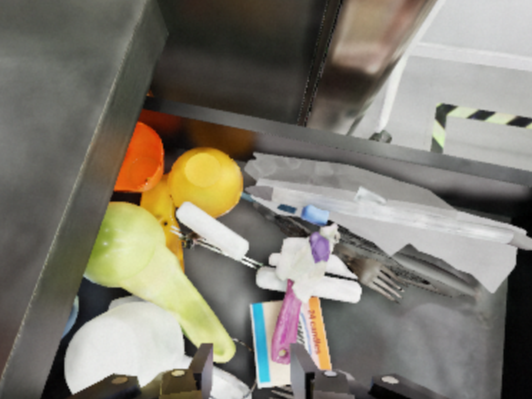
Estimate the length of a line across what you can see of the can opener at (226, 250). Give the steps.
Actual size: about 12.1 cm
Edges: (177, 218), (286, 290)
Size in pixels = sqrt((286 - 177)^2 + (290 - 218)^2) = 131 px
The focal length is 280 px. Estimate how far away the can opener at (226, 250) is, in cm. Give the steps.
Depth = focal length * actual size / size in pixels = 280 * 12.1 / 131 = 25.9 cm
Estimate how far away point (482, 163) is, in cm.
22.5
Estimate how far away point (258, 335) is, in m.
0.257
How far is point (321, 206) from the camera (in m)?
0.248
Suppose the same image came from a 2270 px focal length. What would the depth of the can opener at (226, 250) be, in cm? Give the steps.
Depth = focal length * actual size / size in pixels = 2270 * 12.1 / 131 = 209.7 cm
